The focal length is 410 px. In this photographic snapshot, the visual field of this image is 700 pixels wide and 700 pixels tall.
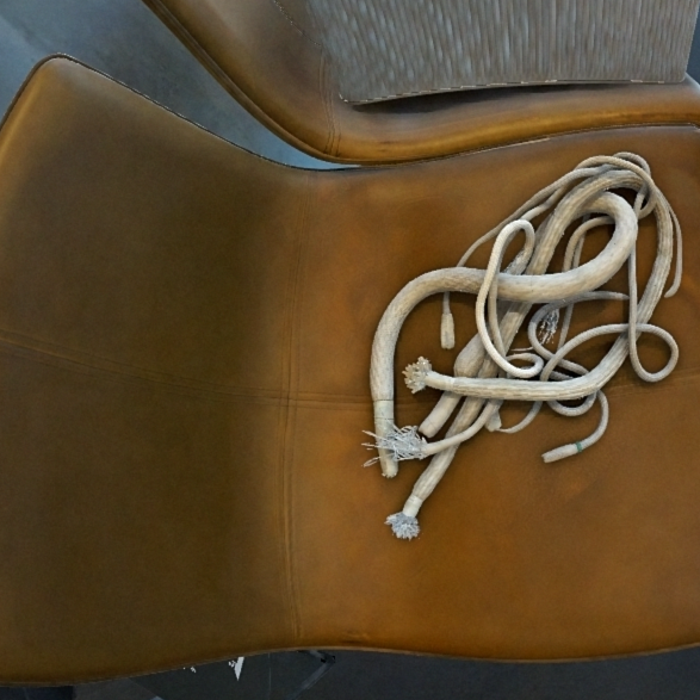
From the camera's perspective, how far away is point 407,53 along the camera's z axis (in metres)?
0.303

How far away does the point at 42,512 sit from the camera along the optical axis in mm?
158

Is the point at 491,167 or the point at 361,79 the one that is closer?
the point at 491,167

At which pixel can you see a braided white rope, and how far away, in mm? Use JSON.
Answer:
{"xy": [423, 369], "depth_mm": 297}

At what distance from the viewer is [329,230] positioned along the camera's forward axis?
34.9 cm

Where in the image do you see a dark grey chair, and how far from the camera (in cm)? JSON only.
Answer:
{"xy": [190, 689], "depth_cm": 61.5}

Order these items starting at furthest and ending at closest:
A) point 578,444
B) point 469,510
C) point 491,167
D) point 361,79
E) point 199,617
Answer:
point 361,79 → point 491,167 → point 469,510 → point 578,444 → point 199,617

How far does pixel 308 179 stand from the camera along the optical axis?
13.59 inches

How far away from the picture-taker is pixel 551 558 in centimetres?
25.5

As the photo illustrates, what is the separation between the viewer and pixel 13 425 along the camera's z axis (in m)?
0.155

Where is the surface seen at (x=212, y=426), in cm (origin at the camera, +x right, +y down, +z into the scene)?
(-9.8, 5.5, 28.1)

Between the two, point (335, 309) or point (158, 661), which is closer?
point (158, 661)

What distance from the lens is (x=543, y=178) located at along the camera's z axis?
29.6cm

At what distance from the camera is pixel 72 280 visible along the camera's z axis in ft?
0.618

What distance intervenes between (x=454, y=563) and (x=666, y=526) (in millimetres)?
165

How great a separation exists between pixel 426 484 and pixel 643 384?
0.188m

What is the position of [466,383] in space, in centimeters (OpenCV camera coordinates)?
(8.4, 2.5, 28.9)

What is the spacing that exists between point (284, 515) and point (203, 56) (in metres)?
0.357

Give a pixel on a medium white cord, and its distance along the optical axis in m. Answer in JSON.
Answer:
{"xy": [423, 447], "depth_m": 0.301}

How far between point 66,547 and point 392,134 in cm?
40.7
